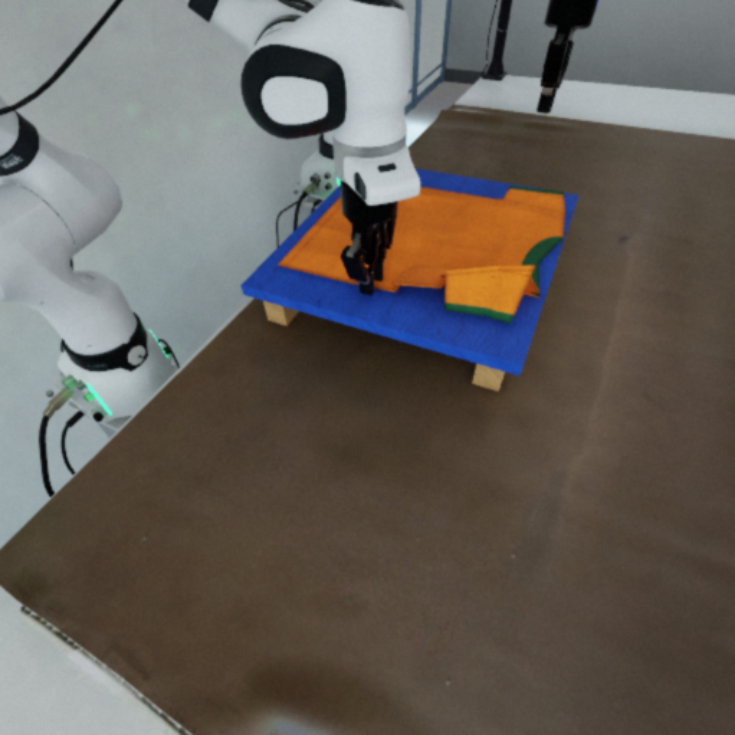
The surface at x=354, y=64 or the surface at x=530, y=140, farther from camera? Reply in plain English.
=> In this photo, of the surface at x=354, y=64 and the surface at x=530, y=140, the more distant one is the surface at x=530, y=140.
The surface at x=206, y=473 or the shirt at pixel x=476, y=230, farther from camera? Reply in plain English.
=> In this photo, of the surface at x=206, y=473 and the shirt at pixel x=476, y=230, the more distant one is the shirt at pixel x=476, y=230.
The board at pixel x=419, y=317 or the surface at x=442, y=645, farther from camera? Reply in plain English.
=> In this photo, of the board at pixel x=419, y=317 and the surface at x=442, y=645, the more distant one is the board at pixel x=419, y=317.
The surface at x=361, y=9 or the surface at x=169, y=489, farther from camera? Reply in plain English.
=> In this photo, of the surface at x=361, y=9 and the surface at x=169, y=489, the more distant one is the surface at x=169, y=489.
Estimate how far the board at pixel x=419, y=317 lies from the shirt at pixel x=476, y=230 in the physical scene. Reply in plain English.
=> The straight-line distance between the shirt at pixel x=476, y=230 and the board at pixel x=419, y=317 is 24.4 centimetres.
